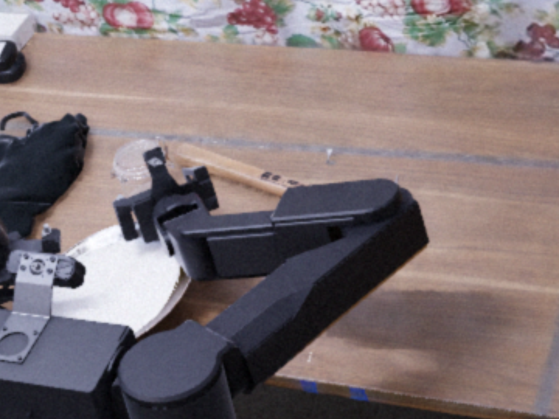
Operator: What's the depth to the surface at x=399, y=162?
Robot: 8 ft
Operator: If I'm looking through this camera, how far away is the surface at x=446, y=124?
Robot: 8 ft
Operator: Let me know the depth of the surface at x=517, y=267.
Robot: 7 ft
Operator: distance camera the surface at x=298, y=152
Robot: 8 ft
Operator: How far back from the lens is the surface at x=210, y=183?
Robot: 7 ft
